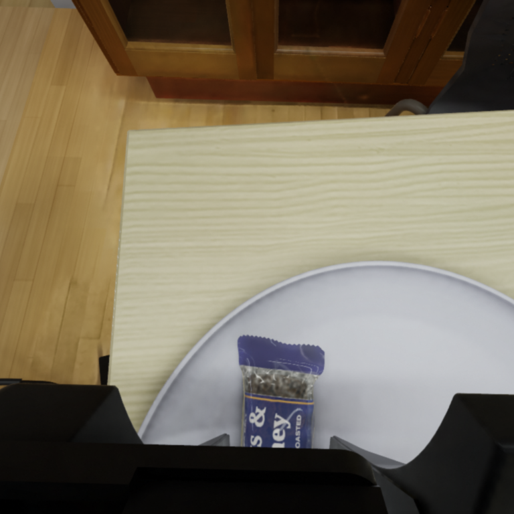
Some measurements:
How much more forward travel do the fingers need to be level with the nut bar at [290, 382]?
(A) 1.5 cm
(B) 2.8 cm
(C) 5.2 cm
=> (A)
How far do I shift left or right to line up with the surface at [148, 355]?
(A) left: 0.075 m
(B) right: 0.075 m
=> (A)
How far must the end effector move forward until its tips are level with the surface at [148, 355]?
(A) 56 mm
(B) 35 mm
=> (B)
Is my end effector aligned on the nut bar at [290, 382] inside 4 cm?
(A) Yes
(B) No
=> (A)
